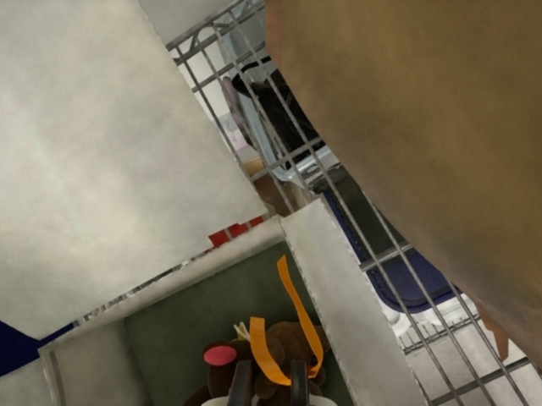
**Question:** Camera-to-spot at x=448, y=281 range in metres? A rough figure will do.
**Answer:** It's about 0.27 m away.

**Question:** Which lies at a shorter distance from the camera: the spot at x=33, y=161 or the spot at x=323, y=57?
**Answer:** The spot at x=33, y=161 is nearer.

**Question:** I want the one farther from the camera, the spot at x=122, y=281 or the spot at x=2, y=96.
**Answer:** That's the spot at x=122, y=281.

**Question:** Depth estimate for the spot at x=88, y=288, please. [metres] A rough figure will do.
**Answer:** Roughly 0.17 m from the viewpoint.

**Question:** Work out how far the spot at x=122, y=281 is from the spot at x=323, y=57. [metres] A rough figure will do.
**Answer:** Somewhere around 0.17 m.

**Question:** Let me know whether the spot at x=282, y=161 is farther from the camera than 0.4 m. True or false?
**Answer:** False.

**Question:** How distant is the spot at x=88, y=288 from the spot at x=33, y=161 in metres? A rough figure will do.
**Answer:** roughly 0.07 m

